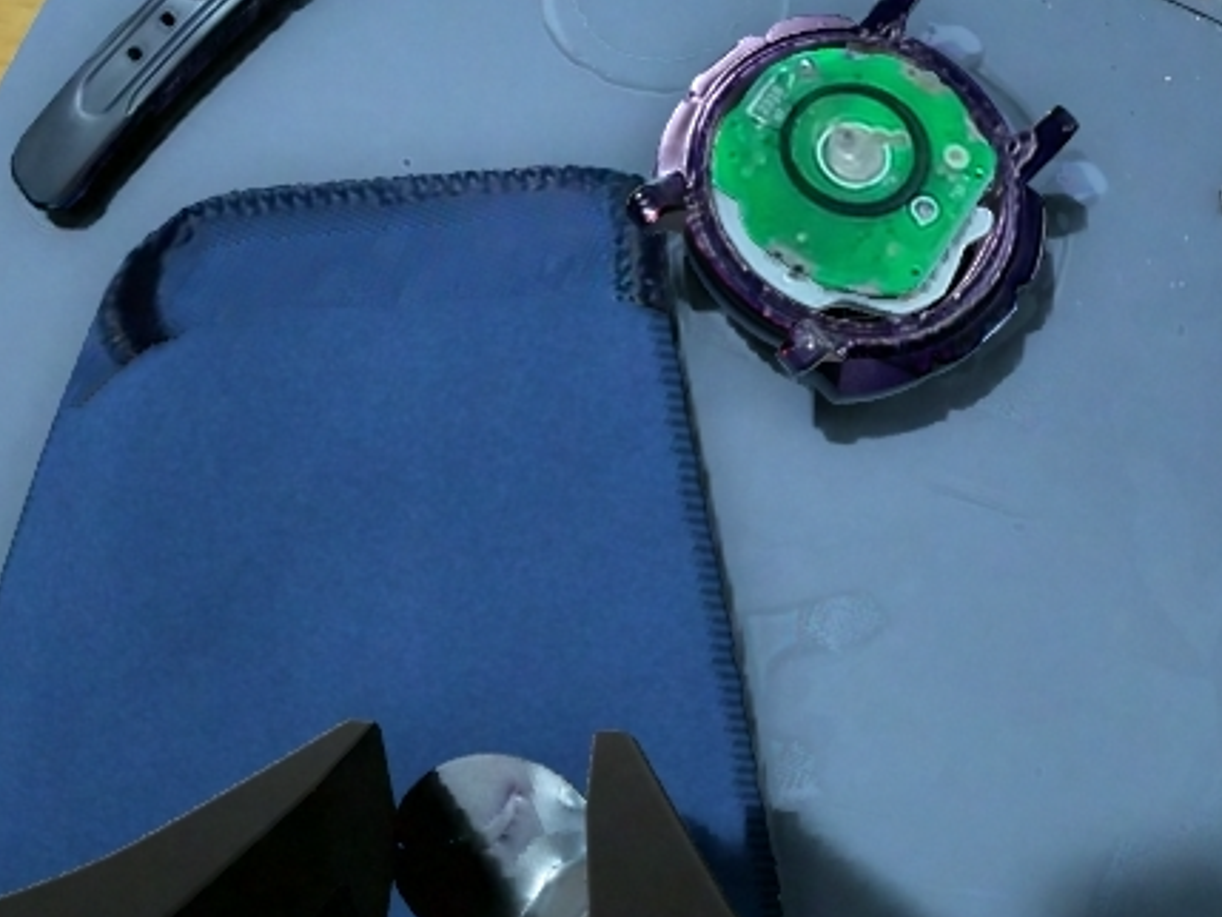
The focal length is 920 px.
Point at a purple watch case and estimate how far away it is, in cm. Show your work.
Location: (1018, 217)
Edge pixels: (728, 51), (1010, 318)
Apparent span = √((1010 - 728)² + (318 - 51)²) = 388 px
Physical span ≈ 5.4 cm
Depth = focal length · physical span / apparent span = 920 · 5.4 / 388 = 12.8 cm
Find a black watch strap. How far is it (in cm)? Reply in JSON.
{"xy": [109, 92], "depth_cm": 13.3}
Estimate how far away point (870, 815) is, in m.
0.114
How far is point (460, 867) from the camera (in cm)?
7.2
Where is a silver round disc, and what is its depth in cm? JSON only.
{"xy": [477, 835], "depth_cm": 7.3}
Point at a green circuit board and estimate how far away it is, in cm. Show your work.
Location: (893, 140)
Edge pixels: (746, 96), (956, 231)
Apparent span = √((956 - 746)² + (231 - 96)²) = 250 px
Physical span ≈ 3.3 cm
Depth = focal length · physical span / apparent span = 920 · 3.3 / 250 = 12.1 cm
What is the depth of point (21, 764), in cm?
10.4
